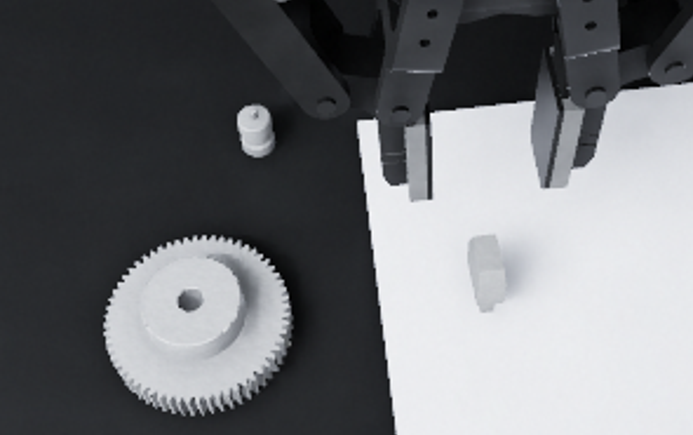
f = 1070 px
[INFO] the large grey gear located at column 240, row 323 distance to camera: 343 mm.
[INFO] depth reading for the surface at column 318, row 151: 396 mm.
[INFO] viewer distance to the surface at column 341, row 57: 265 mm.
